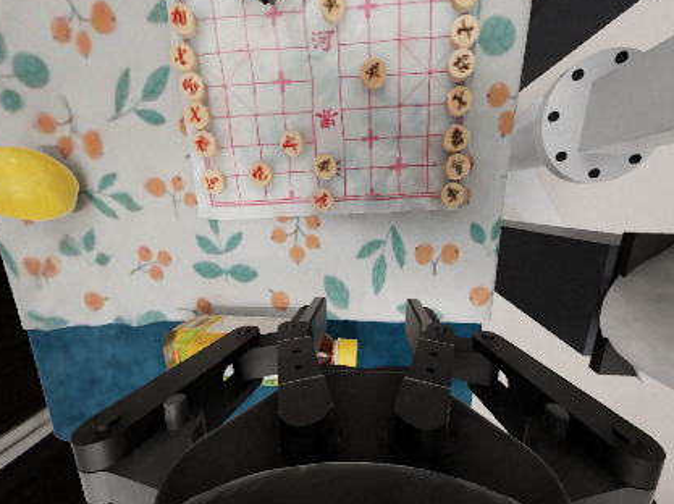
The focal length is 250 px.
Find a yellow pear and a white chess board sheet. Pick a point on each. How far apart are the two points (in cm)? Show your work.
Yellow pear: at (4, 175), depth ≈ 22.5 cm
White chess board sheet: at (269, 46), depth ≈ 24.4 cm
Difference across the image ≈ 26.8 cm
Depth difference = 24.4 − 22.5 = 1.9 cm
Distance = √(difference across the image² + depth difference²) = √(26.8² + 1.9²) = 26.9 cm
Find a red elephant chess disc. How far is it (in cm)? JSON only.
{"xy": [185, 18], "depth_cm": 23.4}
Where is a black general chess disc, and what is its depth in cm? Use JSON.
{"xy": [463, 65], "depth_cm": 23.2}
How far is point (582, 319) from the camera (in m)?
0.311
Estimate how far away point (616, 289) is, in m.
0.274
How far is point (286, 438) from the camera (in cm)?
5.3
